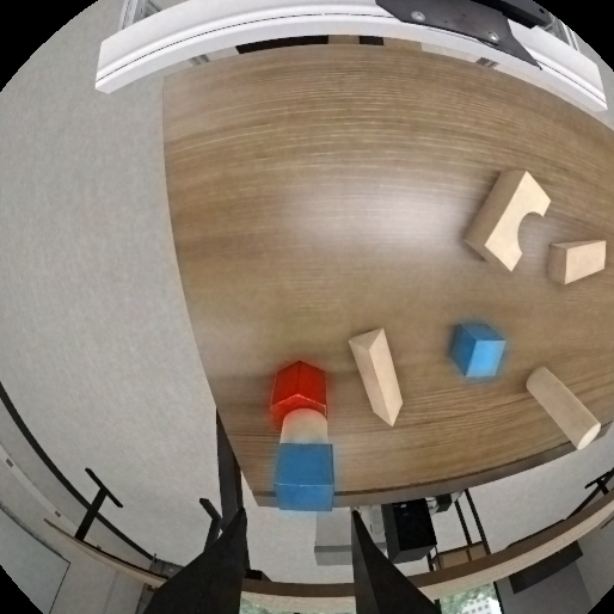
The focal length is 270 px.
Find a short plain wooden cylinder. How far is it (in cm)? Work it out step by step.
Location: (313, 424)
Opposite edges: (283, 425), (327, 427)
Apparent size = sqrt((327 - 283)^2 + (427 - 425)^2) = 44 px
Real size: about 2.8 cm
Depth = focal length * real size / apparent size = 270 * 2.8 / 44 = 17.2 cm
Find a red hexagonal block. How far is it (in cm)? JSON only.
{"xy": [295, 394], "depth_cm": 16.6}
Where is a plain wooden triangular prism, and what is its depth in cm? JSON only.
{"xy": [374, 349], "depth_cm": 17.6}
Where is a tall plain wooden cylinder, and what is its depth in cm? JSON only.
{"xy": [540, 380], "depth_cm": 19.2}
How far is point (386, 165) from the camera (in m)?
0.142
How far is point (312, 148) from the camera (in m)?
0.139
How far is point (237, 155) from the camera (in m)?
0.141
